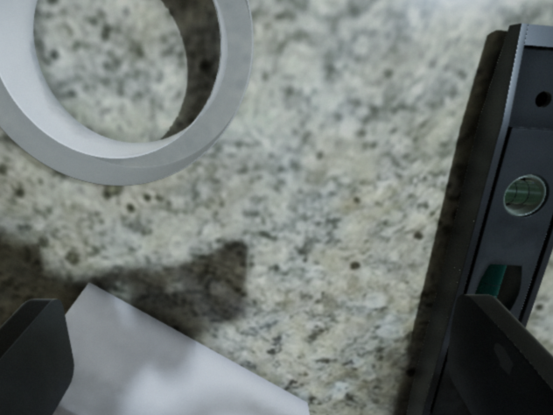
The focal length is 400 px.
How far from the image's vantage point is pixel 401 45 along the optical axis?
16.8 cm

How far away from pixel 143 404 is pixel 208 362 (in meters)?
0.05

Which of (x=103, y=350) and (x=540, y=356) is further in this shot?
(x=103, y=350)

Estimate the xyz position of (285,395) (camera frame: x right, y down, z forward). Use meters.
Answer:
(0.005, 0.102, 0.218)

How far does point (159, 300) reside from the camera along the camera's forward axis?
0.20 m

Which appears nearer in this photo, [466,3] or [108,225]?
[466,3]

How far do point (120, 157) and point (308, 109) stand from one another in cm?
8.0

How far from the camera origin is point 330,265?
0.654 ft

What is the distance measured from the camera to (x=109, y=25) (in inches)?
6.20

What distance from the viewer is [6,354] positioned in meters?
0.07

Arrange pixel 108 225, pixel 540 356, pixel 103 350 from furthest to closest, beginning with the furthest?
pixel 108 225 → pixel 103 350 → pixel 540 356

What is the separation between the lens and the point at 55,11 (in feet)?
0.51

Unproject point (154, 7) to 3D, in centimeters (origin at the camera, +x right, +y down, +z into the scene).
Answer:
(-4.8, -7.9, 15.7)

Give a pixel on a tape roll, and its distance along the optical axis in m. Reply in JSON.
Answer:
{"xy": [17, 101], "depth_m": 0.136}

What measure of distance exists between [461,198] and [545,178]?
0.03m

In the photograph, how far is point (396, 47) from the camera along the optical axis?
0.552 ft

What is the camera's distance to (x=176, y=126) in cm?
17.2

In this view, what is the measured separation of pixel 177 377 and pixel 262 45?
0.485 feet
